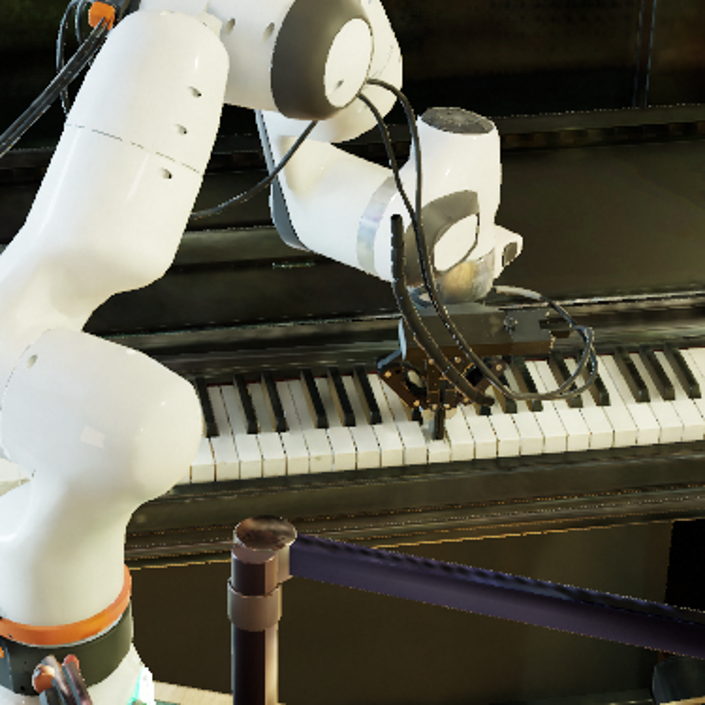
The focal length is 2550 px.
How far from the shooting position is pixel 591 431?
8.375 feet

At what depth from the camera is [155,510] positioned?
8.121ft

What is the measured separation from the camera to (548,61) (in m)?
2.658

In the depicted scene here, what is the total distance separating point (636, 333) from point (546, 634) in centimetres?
62.3

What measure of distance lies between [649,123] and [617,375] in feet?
0.856

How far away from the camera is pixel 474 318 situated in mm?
2388

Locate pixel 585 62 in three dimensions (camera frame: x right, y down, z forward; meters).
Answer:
(0.241, -0.300, 2.668)

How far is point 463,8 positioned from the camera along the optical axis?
260.9cm

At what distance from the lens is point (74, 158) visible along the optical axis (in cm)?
186.4

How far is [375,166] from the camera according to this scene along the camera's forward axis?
2.335m

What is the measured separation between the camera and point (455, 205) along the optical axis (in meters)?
2.305

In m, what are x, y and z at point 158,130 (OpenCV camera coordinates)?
(-0.141, -0.161, 1.857)

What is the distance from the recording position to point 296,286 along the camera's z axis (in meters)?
2.598

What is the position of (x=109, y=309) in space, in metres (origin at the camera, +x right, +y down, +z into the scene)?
(-0.244, -0.044, 2.565)
